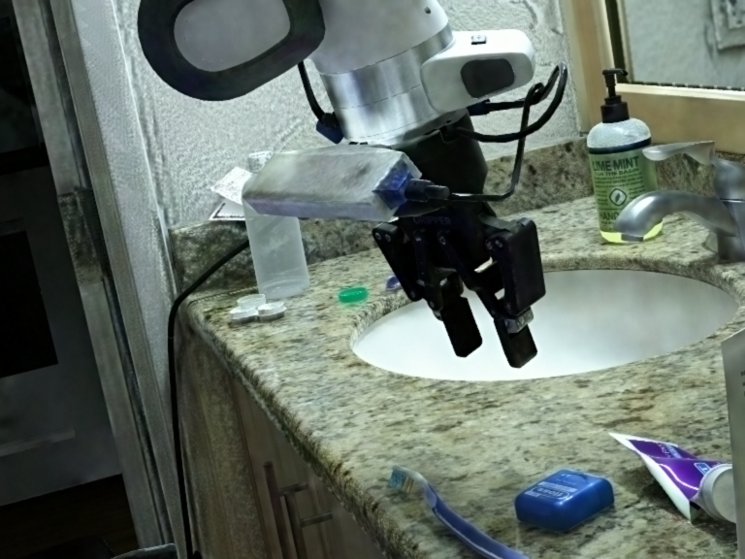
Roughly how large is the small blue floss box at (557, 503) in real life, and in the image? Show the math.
Physical size ~ 5.4 cm
Opposite edges: (524, 522), (603, 478)
Apparent size = sqrt((603 - 524)**2 + (522 - 478)**2) = 90 px
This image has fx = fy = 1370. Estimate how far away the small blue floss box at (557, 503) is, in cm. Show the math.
Distance from the camera = focal length * physical size / apparent size = 1370 * 5.4 / 90 = 82.2 cm
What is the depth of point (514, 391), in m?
1.06
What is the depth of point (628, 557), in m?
0.75
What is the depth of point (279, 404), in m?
1.15
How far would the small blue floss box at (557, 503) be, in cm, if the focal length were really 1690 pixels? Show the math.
Distance from the camera = focal length * physical size / apparent size = 1690 * 5.4 / 90 = 101.4 cm
